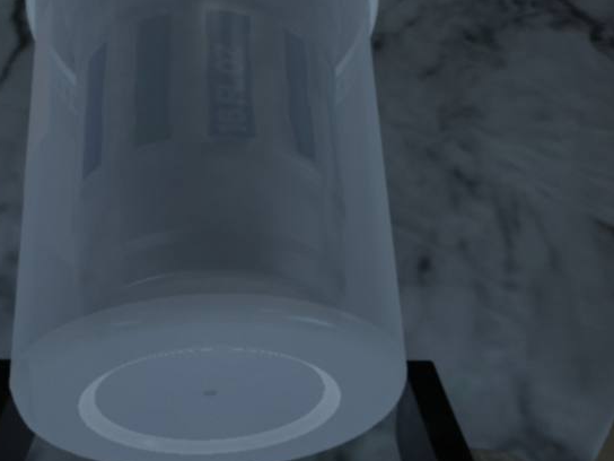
**Hey, which is nearer the camera, pixel (571, 52) or the clear cup at (167, 339)?**
The clear cup at (167, 339).

**Between pixel (536, 323) and pixel (435, 434), which is nearer the lens?**
Pixel (435, 434).

**Length of the straight line joining pixel (536, 323) and the clear cup at (167, 339)? No need to be exact. Say it as you would aloud.**
Sixteen centimetres.

**Which is the closer of the two, pixel (531, 101) or pixel (410, 301)?**
Pixel (410, 301).

**What is the direct line distance between pixel (526, 170) and pixel (531, 101)? No need to be exact. Say it as you would aloud.**
Four centimetres.

